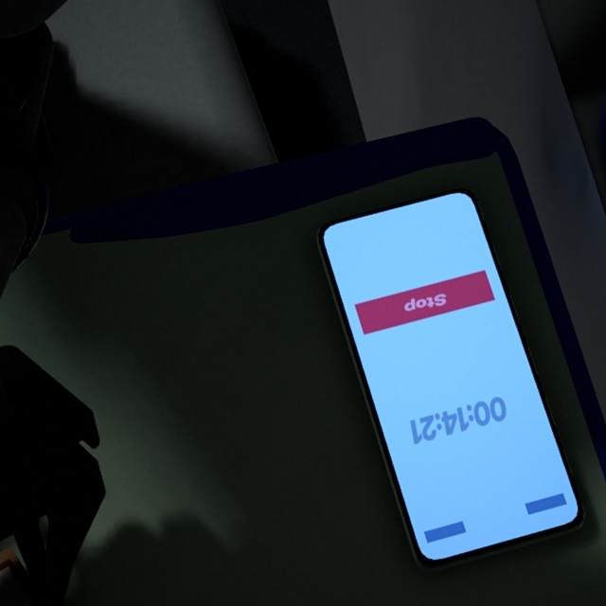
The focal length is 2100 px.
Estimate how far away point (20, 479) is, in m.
0.763
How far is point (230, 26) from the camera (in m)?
1.799
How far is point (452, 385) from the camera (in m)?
0.889
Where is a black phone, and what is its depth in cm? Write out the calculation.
Position in the image: (421, 385)
Edge pixels: (397, 204), (504, 551)
Apparent size = sqrt((504 - 397)**2 + (551 - 204)**2) = 363 px
True size ~ 16.2 cm
Distance = focal length * true size / apparent size = 2100 * 16.2 / 363 = 93.7 cm
